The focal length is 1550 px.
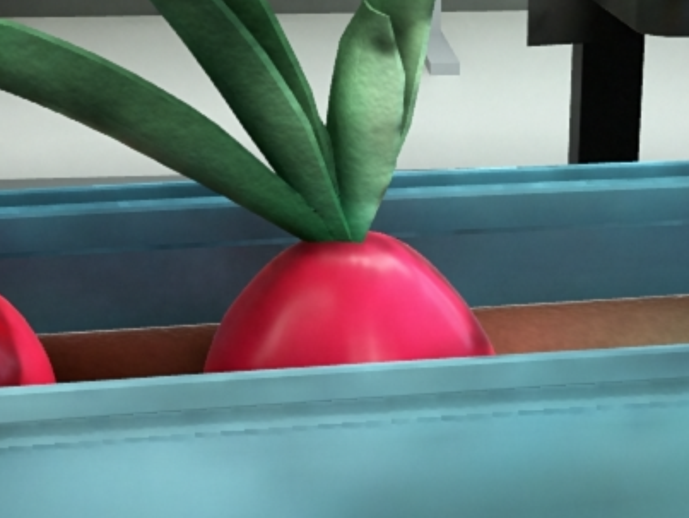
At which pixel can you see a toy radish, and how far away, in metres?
(320, 281), 0.262 metres

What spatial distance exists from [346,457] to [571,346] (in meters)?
0.072

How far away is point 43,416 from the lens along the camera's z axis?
0.220 m

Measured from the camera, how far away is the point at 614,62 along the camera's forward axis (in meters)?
1.810

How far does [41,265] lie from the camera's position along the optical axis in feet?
1.008

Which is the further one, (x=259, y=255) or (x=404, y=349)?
(x=259, y=255)

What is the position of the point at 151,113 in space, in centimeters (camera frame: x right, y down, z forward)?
(-3.1, -2.4, 25.3)

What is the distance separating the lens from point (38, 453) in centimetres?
22.8

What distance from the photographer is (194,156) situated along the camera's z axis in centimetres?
25.9

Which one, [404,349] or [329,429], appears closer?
[329,429]

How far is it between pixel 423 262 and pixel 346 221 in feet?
0.054

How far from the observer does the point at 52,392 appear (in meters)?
0.219

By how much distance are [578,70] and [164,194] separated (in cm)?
155.7

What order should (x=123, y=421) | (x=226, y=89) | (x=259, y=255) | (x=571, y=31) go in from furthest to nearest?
(x=571, y=31) > (x=259, y=255) > (x=226, y=89) > (x=123, y=421)

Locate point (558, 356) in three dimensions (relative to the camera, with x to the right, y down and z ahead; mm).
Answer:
(32, 14, 228)

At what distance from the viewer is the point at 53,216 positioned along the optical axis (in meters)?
0.307

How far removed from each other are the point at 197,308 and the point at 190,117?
69mm

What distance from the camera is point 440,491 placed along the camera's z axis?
240 mm
